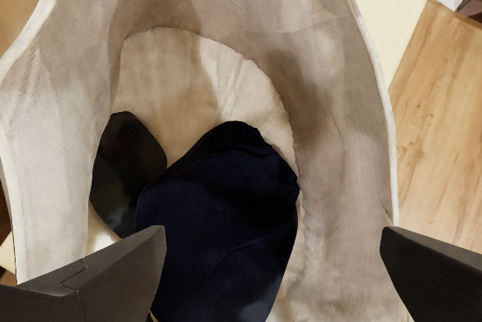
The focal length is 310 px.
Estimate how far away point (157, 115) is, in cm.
55.4
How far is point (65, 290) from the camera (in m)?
0.061
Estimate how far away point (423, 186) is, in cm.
110.0
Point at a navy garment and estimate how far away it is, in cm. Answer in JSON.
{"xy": [252, 186], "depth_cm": 43.1}
